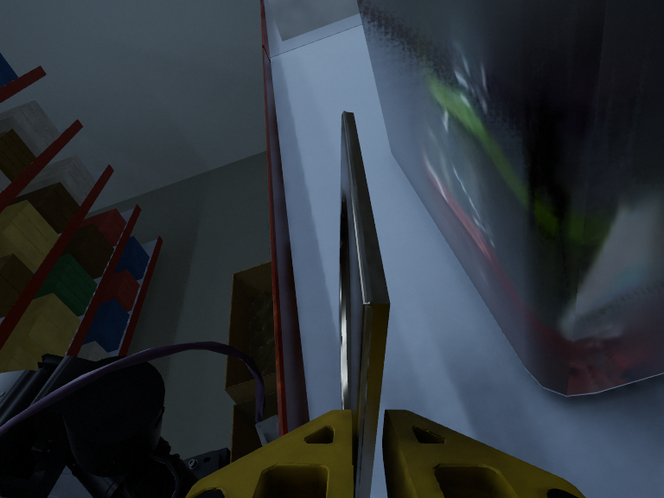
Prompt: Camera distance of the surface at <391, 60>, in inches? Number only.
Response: 9.9

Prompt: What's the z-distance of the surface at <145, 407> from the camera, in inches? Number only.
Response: 10.1

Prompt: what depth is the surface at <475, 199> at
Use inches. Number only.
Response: 7.0

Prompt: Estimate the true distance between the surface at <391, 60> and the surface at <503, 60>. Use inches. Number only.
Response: 6.0

